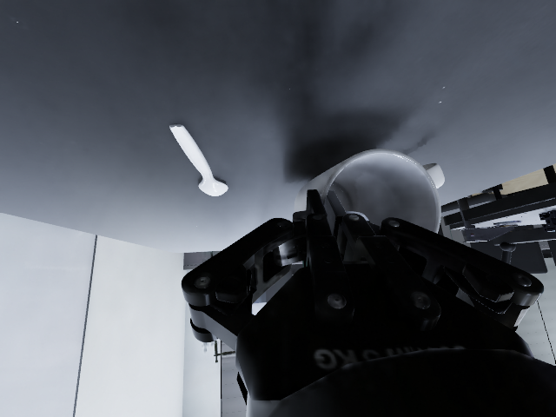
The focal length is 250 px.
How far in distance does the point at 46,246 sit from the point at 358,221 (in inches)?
47.62

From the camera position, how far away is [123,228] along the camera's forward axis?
0.48m

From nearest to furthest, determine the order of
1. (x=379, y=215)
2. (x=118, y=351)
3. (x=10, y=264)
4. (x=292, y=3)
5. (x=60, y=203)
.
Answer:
(x=292, y=3) → (x=379, y=215) → (x=60, y=203) → (x=10, y=264) → (x=118, y=351)

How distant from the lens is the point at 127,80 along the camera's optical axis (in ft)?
0.42

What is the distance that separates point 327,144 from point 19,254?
42.98 inches

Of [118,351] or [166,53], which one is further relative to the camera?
[118,351]

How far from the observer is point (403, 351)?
0.07m

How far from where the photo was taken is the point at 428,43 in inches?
4.64

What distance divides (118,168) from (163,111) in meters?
0.11

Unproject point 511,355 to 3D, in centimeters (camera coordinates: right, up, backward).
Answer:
(3.8, -2.4, -4.0)

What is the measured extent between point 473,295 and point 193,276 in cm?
10.1

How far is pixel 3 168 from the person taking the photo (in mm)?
213

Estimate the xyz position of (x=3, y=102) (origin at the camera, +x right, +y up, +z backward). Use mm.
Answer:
(-154, 59, -138)

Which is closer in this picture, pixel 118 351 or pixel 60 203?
pixel 60 203

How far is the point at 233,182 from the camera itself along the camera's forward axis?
0.914 feet

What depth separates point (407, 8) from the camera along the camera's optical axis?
10.1cm

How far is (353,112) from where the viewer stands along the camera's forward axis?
0.547 feet

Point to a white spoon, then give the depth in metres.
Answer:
(211, 185), 0.260 metres
